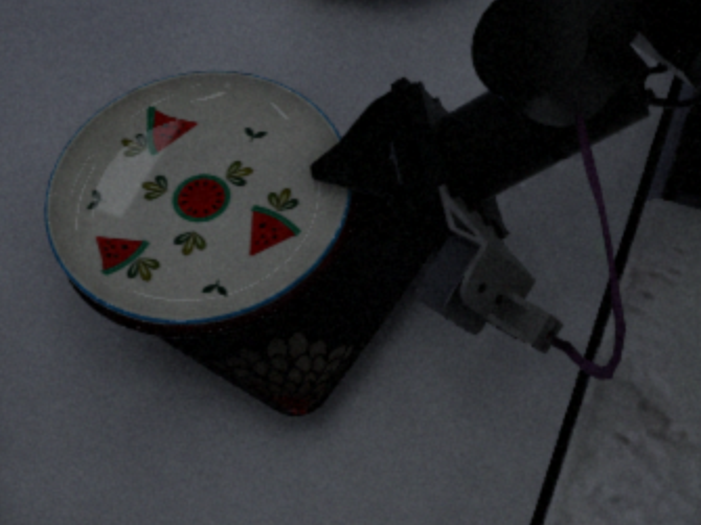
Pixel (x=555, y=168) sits 71 centimetres from the camera.
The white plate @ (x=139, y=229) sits 58 centimetres from the camera.
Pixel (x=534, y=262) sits 67 centimetres from the camera.
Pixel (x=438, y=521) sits 57 centimetres from the camera.
